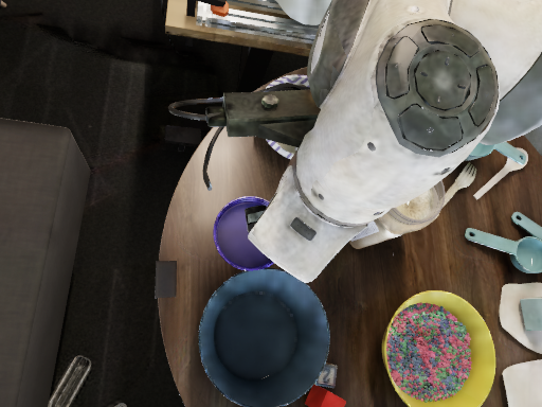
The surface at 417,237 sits 71.3 cm from the camera.
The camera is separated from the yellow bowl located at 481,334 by 63.6 cm.
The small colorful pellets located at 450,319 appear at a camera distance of 65.0 cm.
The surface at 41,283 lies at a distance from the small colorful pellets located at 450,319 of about 102.6 cm.
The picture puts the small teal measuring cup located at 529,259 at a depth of 74.7 cm.
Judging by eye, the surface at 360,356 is 64.2 cm from the camera.
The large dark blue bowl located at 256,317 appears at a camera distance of 61.8 cm.
